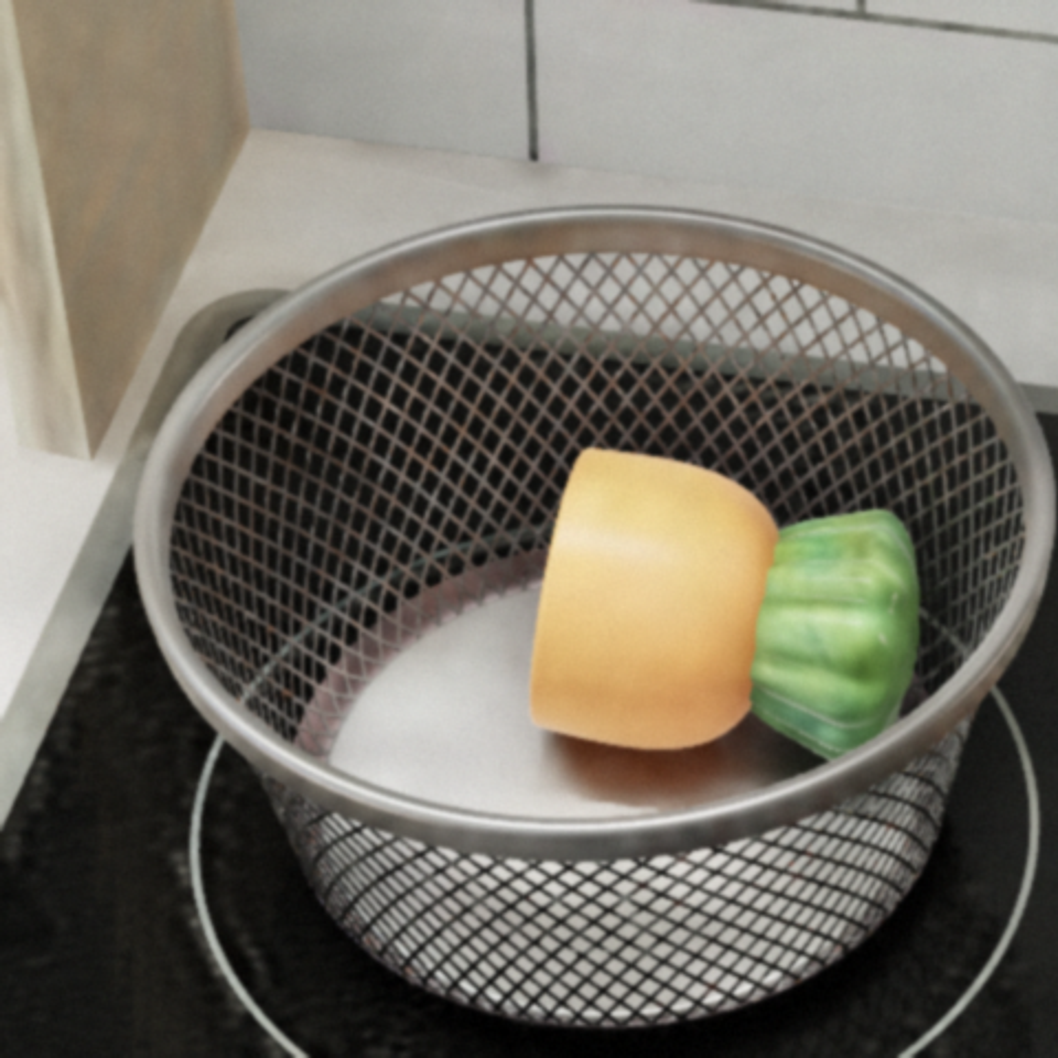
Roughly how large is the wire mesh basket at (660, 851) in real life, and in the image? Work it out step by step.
True size ≈ 10.6 cm
Edges: (167, 414), (958, 761)
Apparent size = √((958 − 167)² + (761 − 414)²) = 864 px
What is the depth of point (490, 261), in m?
0.546
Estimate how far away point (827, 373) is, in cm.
60.1
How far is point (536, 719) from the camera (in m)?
0.535
